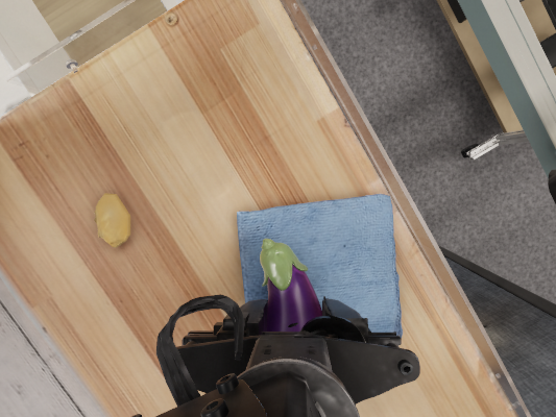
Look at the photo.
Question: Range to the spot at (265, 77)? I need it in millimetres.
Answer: About 208 millimetres

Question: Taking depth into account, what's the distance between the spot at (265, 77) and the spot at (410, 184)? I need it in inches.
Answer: About 27 inches

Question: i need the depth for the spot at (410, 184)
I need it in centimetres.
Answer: About 80 centimetres

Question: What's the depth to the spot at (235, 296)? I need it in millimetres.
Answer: About 226 millimetres

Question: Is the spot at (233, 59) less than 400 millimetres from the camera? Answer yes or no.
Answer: Yes

